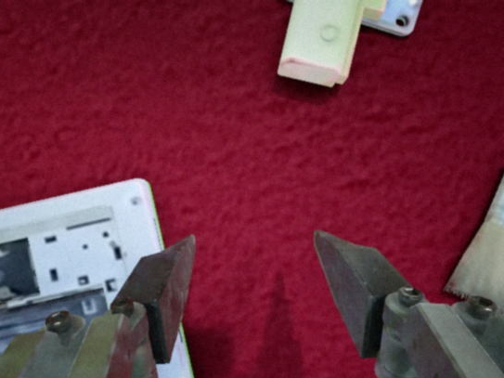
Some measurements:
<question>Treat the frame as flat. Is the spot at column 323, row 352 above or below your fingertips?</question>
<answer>below</answer>
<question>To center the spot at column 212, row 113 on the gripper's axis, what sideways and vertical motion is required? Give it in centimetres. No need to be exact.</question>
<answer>2 centimetres left and 5 centimetres up</answer>
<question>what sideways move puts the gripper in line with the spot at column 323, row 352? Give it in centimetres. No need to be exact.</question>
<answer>5 centimetres right</answer>
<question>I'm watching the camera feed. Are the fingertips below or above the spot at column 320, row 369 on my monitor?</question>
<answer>above</answer>
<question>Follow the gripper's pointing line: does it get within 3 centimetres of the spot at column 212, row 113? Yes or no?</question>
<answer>no</answer>
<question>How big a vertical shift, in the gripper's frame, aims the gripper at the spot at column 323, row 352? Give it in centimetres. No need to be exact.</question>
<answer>9 centimetres down</answer>
